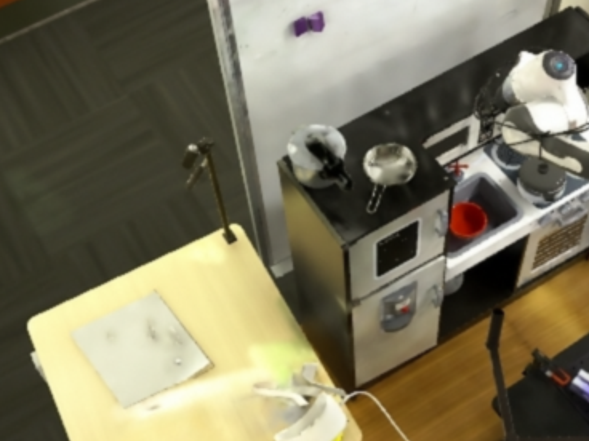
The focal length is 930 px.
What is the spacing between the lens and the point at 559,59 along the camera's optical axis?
74.00 inches

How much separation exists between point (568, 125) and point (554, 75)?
0.360 feet

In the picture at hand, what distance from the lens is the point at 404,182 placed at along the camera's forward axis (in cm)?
213.3

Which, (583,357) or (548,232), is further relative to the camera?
(548,232)

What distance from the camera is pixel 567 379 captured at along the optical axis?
2311 mm

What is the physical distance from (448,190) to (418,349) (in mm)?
758

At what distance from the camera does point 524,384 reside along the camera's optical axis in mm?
2334

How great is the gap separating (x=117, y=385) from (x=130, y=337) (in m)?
0.142

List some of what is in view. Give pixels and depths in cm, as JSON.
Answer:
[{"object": "silver frying pan", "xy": [394, 163], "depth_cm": 217.6}, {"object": "oven door", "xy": [559, 235], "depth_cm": 275.5}, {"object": "freezer door", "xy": [384, 246], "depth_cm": 217.8}, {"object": "light grey board", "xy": [140, 360], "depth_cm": 253.6}, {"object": "fridge door", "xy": [389, 339], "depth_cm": 259.4}, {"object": "white headset", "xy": [312, 425], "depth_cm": 230.4}]

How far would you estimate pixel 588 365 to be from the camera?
7.659 feet

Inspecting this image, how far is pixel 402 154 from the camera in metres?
2.182

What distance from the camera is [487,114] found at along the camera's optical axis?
2109mm

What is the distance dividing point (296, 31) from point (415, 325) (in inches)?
34.97

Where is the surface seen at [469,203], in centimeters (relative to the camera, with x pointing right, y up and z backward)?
(48.1, 4.7, -256.2)

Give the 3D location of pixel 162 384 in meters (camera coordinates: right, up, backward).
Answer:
(-0.354, -0.439, -2.493)

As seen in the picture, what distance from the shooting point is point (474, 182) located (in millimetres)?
2593

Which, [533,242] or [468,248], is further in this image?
[533,242]

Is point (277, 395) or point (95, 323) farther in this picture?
point (95, 323)
